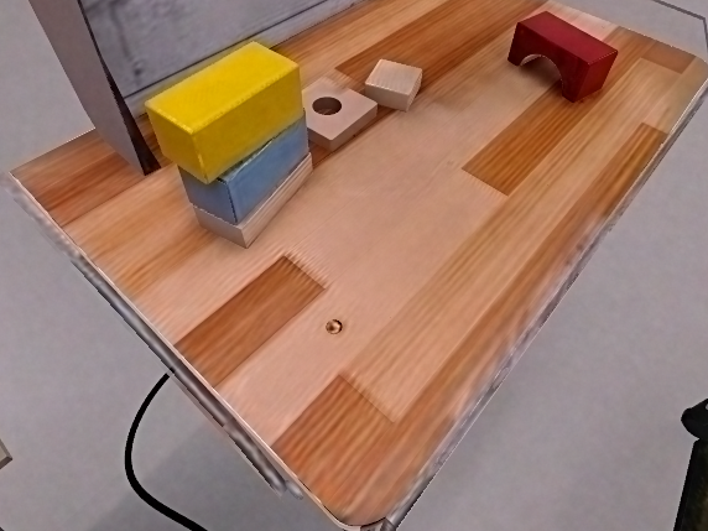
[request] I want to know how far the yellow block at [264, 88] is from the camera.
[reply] 7.6 in
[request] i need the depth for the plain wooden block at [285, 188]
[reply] 9.7 in
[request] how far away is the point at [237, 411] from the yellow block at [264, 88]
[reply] 5.1 in
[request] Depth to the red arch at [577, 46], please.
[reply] 11.6 in
